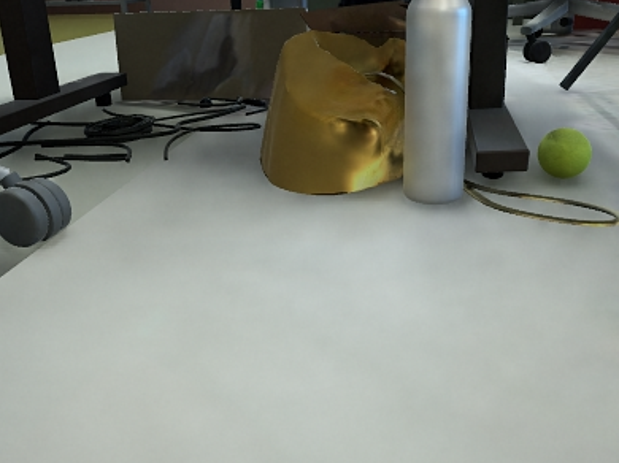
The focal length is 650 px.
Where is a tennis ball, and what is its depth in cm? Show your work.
Location: (561, 143)
Endpoints: (565, 128), (565, 178)
Span in pixels = 178 - 128 = 50 px
Physical span ≈ 6.3 cm
Depth = focal length · physical span / span in pixels = 650 · 6.3 / 50 = 81.9 cm
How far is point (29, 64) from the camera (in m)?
1.137
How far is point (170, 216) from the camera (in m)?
0.762
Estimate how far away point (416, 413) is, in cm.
41.3
